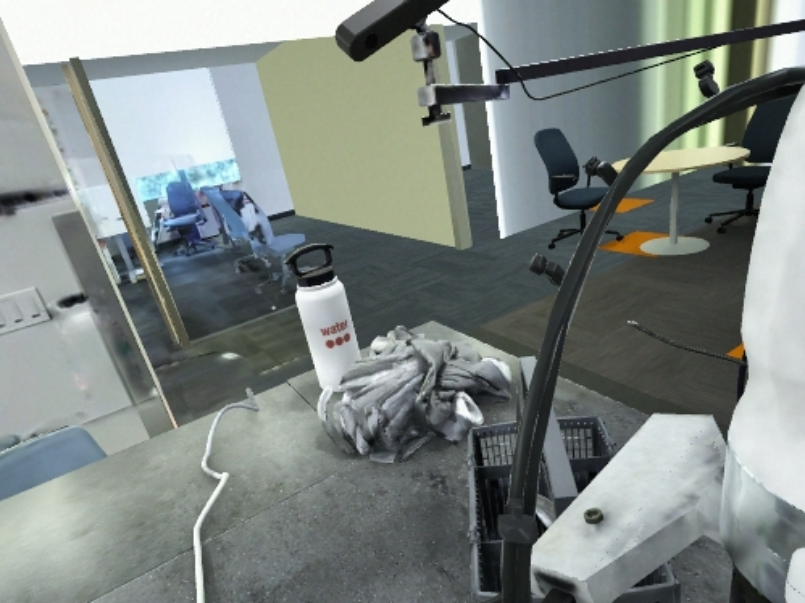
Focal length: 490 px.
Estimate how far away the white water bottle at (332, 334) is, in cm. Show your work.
Physical size ~ 8.9 cm
Opposite edges: (308, 340), (354, 329)
Size in pixels = sqrt((354 - 308)**2 + (340 - 329)**2) = 47 px
Distance from the camera = focal length * physical size / size in pixels = 490 * 8.9 / 47 = 92.8 cm
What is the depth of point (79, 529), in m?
0.72
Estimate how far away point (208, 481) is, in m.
0.77
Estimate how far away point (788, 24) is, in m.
0.93
